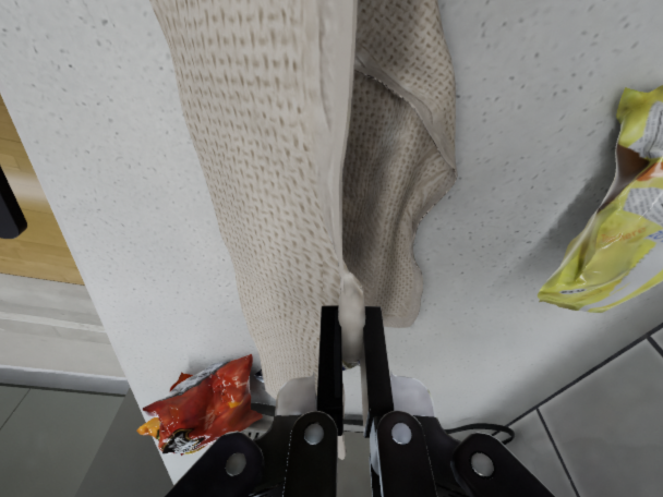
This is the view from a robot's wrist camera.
Can you tell me which is farther away, the yellow snack wrapper at (657,173) or the red snack bag at (195,415)?
Answer: the red snack bag
How far is it from the yellow snack wrapper at (657,173) over to the red snack bag at (195,415)?
Answer: 46 centimetres
camera distance: point (36,195) less than point (183,150)? Write 1 for yes and 0 for no.
Answer: 0
Is the camera closer to point (159,363) than to point (260,496)? Write 1 for yes and 0 for no.
Answer: 0
For point (384,377) and point (395,84), whose distance to the camera is larger?
Answer: point (395,84)
Please determine how far apart point (260,496) and point (384,377) are.
Answer: 4 centimetres
